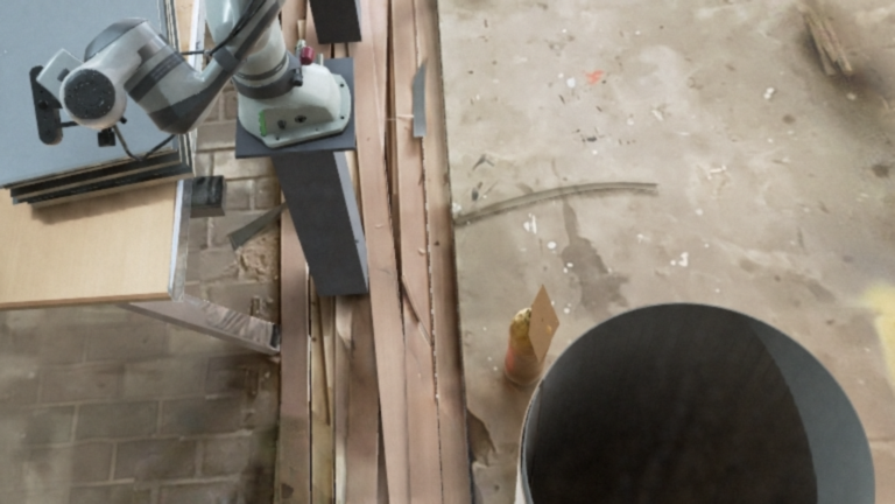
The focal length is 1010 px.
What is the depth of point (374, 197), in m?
2.77
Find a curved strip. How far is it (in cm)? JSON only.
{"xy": [513, 201], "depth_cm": 267.5}
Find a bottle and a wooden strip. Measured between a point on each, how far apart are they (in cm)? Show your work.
Bottle: at (522, 369), depth ~ 232.6 cm
Wooden strip: at (441, 302), depth ~ 260.2 cm
Gap across the image ~ 23.6 cm
Depth gap = 260.2 - 232.6 = 27.6 cm
Distance = sqrt(gap across the image**2 + depth gap**2) = sqrt(23.6**2 + 27.6**2) = 36.3 cm
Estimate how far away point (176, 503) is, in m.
2.44
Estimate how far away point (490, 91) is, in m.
2.85
